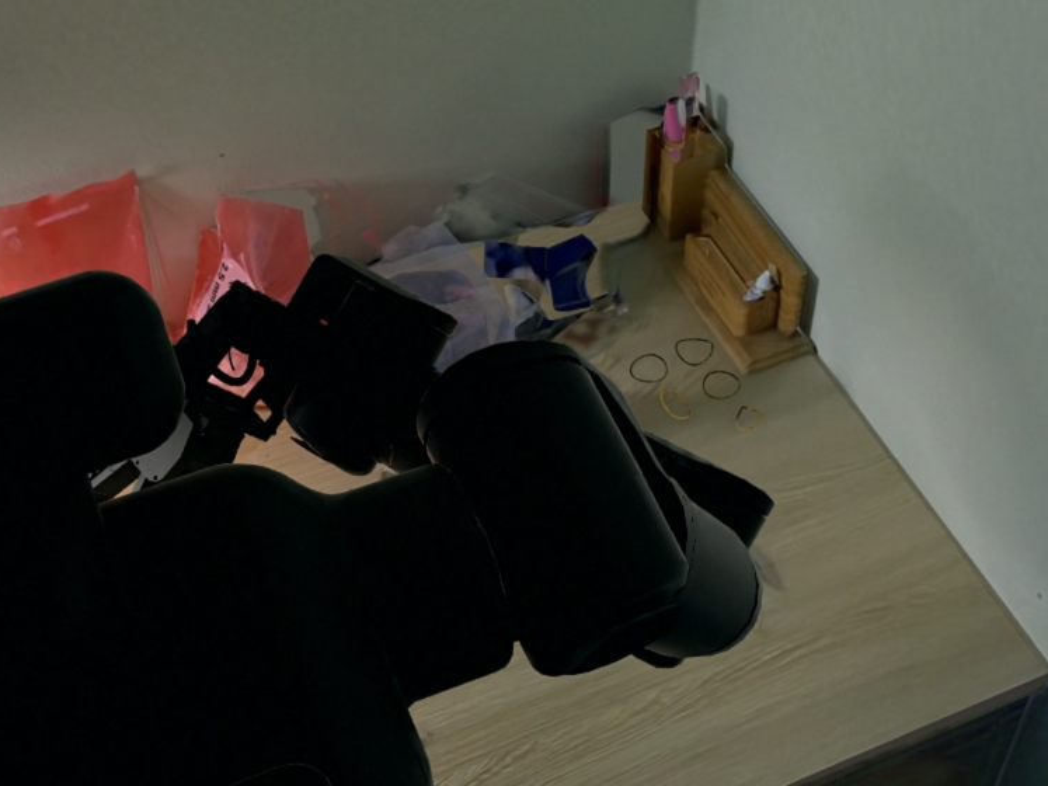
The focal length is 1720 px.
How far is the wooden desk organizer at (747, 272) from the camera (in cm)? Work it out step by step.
True span ≈ 24.3 cm
Opposite edges: (646, 134), (795, 357)
Span in pixels = √((795 - 646)² + (357 - 134)²) = 268 px
Distance from the camera = focal length × true span / span in pixels = 1720 × 24.3 / 268 = 156.0 cm
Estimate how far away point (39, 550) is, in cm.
68.3
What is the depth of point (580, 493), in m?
0.765
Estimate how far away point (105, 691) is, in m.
0.668
